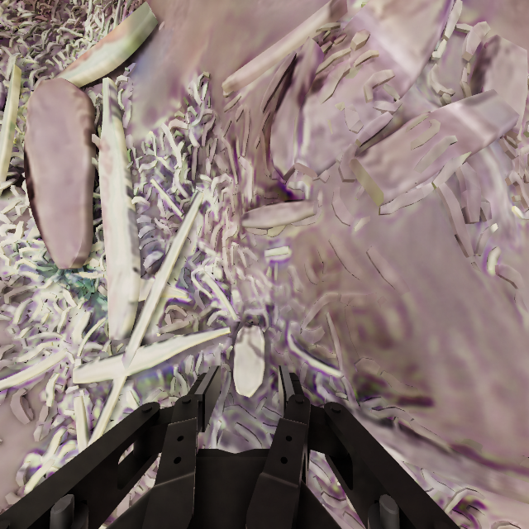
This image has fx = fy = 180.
Please tell me the depth of the curved wood offcut at <144, 15> as seen from the camera. Reply in plain English.
Answer:
Looking through the camera, the curved wood offcut at <144, 15> is about 17.6 cm away.
Please tell me the depth of the pale wood chunk at <247, 376> as seen from the camera. Reply in plain English.
Answer:
Looking through the camera, the pale wood chunk at <247, 376> is about 16.5 cm away.
Please tell me the depth of the pale wood offcut at <119, 192> as seen from the camera. Reply in plain English.
Answer:
Looking through the camera, the pale wood offcut at <119, 192> is about 18.2 cm away.
What's the span of the pale wood offcut at <119, 192> along its longest direction? Reply in plain English.
Answer:
The object referred to as the pale wood offcut at <119, 192> is roughly 26.9 cm long.
The pale wood chunk at <247, 376> — how long is it? Reply in plain English.
Answer:
The maximum extent of the pale wood chunk at <247, 376> is roughly 6.4 cm.
Can I get the width of the pale wood chunk at <247, 376>? Reply in plain English.
Answer:
From the image, the width of the pale wood chunk at <247, 376> is estimated at 2.8 cm.
Estimate the distance that separates the curved wood offcut at <144, 15> and the pale wood chunk at <247, 376>. Reply in plain English.
Answer:
The straight-line distance between the curved wood offcut at <144, 15> and the pale wood chunk at <247, 376> is 35.7 cm.
